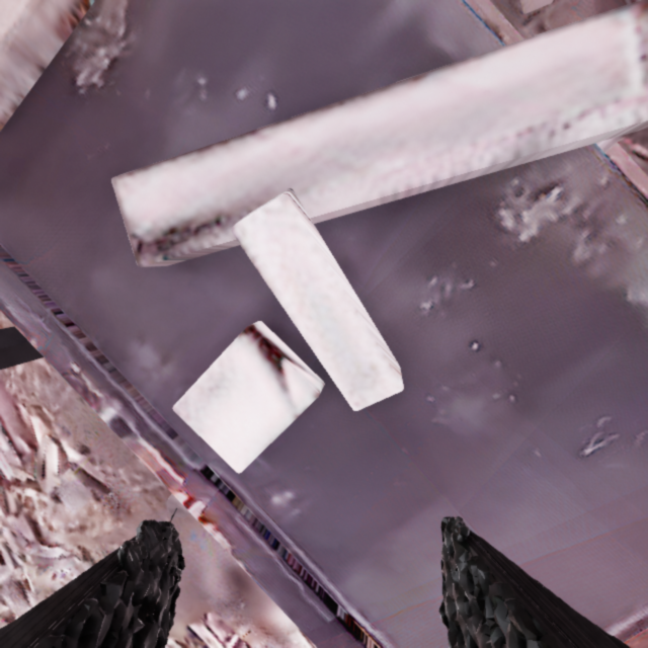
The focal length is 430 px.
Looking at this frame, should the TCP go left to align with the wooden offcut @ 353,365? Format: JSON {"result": false}
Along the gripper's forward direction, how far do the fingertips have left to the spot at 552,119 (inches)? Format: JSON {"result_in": 5.4}
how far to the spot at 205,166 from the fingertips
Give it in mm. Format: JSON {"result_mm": 187}
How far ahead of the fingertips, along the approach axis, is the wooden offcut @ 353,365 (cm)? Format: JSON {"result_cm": 13.2}
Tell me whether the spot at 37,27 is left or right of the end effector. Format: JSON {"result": "left"}
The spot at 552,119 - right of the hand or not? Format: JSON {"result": true}
